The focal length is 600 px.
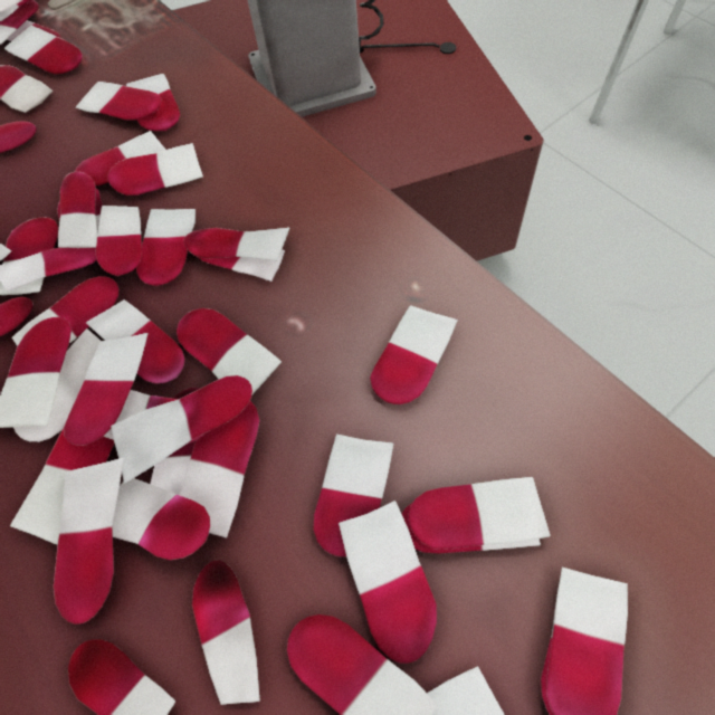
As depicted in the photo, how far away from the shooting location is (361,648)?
20.8 cm

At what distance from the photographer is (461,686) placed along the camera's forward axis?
0.202m

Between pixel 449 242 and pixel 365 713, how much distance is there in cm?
20.2

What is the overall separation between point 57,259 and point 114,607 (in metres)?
0.167

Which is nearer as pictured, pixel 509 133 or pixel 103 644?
pixel 103 644

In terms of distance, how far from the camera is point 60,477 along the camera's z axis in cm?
24.6

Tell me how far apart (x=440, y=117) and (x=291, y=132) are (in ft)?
2.259

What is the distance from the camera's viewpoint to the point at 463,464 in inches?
9.53

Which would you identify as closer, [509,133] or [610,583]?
[610,583]

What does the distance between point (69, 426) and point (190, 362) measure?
5.6 centimetres

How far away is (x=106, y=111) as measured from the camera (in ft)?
1.144

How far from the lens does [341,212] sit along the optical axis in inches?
12.13

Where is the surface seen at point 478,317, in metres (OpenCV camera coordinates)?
(0.055, -0.018, 0.274)

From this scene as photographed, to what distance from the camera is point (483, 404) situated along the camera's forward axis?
0.253 metres

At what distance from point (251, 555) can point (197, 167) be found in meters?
0.206

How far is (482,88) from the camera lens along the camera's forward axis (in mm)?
982

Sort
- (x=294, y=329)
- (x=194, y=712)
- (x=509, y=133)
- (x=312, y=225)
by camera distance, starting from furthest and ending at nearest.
(x=509, y=133), (x=312, y=225), (x=294, y=329), (x=194, y=712)

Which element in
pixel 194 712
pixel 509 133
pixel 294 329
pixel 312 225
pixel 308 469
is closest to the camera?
pixel 194 712

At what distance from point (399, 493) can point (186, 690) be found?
0.102 metres

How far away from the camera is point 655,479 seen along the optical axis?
234 mm

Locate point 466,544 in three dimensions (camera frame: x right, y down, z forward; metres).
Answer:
(0.040, 0.068, 0.221)

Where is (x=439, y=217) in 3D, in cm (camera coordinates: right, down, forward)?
(13.4, -22.8, 98.4)

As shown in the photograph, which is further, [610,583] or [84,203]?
[84,203]
